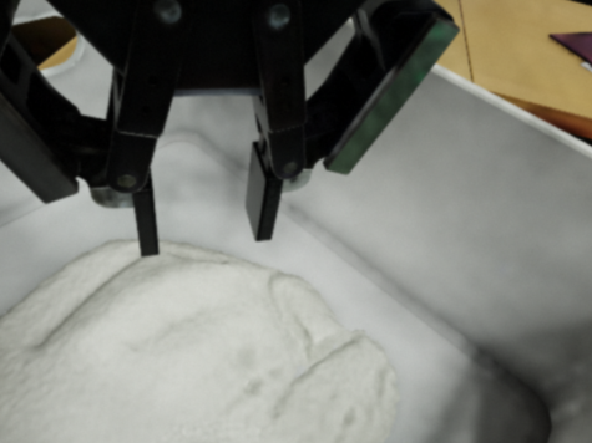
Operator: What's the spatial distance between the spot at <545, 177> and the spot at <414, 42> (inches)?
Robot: 5.4
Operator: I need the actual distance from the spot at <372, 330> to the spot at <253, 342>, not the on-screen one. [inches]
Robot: 3.3
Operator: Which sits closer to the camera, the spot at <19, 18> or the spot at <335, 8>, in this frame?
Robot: spot at <335, 8>
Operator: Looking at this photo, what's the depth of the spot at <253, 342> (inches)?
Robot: 10.7
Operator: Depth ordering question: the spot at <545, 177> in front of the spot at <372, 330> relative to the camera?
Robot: Yes.
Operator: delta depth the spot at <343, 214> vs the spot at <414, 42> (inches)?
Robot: 8.2
